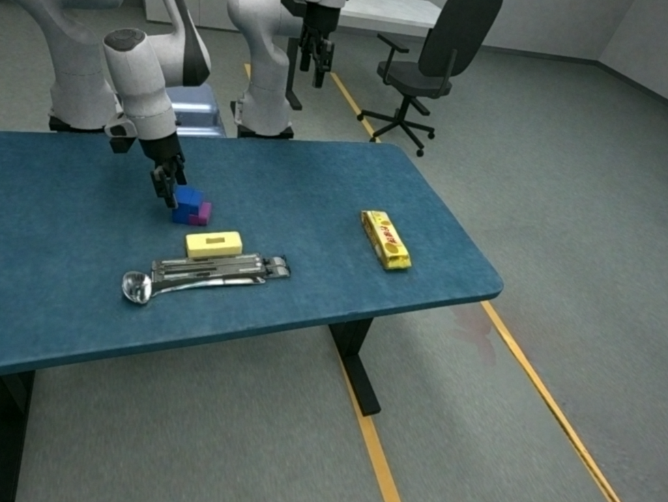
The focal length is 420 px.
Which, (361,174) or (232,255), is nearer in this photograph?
(232,255)

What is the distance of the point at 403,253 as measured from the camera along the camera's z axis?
1.011m

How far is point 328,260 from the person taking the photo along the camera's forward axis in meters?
1.007

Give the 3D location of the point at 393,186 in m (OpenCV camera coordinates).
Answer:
(0.185, -0.200, 1.314)

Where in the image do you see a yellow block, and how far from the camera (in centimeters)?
[217, 243], 91.8 centimeters

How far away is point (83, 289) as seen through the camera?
2.652 ft

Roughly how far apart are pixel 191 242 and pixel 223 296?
0.144 meters

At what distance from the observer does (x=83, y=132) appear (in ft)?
3.866

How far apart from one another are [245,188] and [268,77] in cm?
35.3

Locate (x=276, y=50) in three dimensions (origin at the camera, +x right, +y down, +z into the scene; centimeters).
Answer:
(-16.4, -56.8, 121.8)

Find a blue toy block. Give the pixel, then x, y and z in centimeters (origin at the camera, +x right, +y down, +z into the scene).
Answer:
(183,195), at (-34.0, -12.4, 96.9)

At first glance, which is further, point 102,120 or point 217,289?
point 102,120

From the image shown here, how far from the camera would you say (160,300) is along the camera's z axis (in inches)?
32.47

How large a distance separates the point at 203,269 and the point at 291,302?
19.2cm

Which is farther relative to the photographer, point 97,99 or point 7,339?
point 97,99

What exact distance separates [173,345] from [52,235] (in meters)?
0.369

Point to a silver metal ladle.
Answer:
(131,280)

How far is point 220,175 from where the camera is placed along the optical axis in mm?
1164

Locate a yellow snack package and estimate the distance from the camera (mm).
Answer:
(383, 246), 1016 mm

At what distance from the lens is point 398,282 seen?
1.002 meters

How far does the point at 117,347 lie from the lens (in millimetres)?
738
